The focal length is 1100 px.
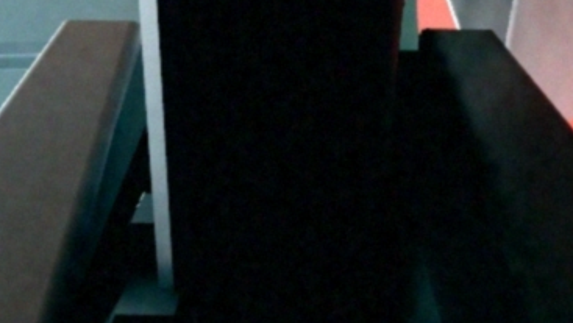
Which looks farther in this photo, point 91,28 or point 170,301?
point 91,28

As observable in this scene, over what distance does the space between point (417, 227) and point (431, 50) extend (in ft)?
0.059

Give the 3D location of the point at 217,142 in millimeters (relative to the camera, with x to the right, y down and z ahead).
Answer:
(-2, -1, 35)

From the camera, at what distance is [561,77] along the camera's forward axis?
0.232 meters

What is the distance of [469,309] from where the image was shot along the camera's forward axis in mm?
37

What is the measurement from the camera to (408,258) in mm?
45

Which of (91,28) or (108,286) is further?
(91,28)

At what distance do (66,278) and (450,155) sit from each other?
0.019 meters

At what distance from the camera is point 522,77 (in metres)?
0.055

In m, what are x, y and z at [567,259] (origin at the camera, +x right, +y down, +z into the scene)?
(0.010, 0.004, 0.039)

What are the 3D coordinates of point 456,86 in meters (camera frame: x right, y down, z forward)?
(0.008, -0.004, 0.054)

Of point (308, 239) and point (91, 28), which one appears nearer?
point (308, 239)

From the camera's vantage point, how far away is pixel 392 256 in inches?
1.95

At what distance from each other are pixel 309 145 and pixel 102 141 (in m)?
0.014

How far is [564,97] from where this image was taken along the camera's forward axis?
23.5cm

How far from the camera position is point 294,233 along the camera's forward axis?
3.8 centimetres

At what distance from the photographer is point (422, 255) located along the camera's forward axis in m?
0.041

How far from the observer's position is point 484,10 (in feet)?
0.888

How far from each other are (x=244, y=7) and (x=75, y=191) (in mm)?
14
